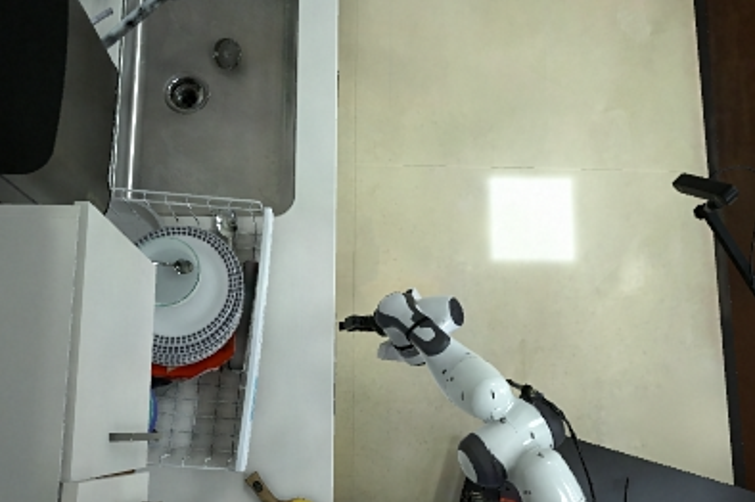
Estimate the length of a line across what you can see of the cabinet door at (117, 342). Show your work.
Actual size ≈ 34.3 cm
Edge pixels: (110, 475), (123, 234)
Size in the image = √((123 − 110)² + (475 − 234)²) = 241 px
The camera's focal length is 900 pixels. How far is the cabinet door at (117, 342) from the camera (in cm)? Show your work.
Depth = focal length × actual size ÷ size in the image = 900 × 34.3 ÷ 241 = 128.1 cm
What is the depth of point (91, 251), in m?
1.14
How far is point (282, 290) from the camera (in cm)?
205.6
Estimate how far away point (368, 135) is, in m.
3.06
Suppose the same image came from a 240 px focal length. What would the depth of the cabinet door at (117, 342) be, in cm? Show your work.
Depth = focal length × actual size ÷ size in the image = 240 × 34.3 ÷ 241 = 34.2 cm
